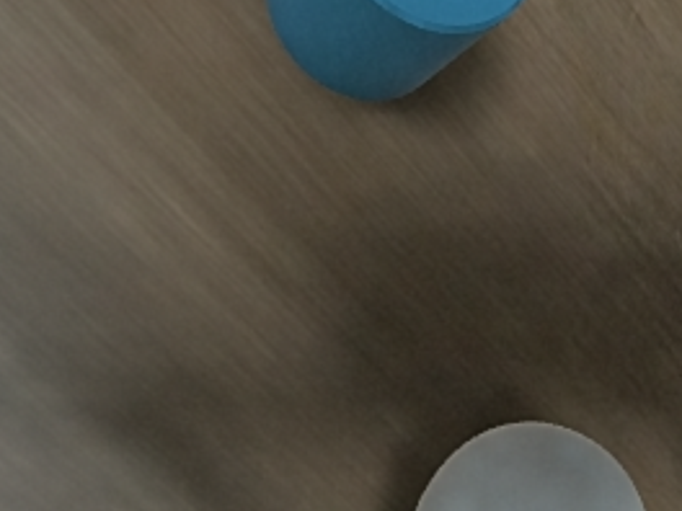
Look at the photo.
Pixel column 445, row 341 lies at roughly 16.1 cm from the camera.
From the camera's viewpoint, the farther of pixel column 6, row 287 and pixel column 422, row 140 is pixel column 422, row 140.
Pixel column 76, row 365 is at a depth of 13.7 cm.
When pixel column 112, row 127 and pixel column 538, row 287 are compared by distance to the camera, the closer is pixel column 112, row 127.
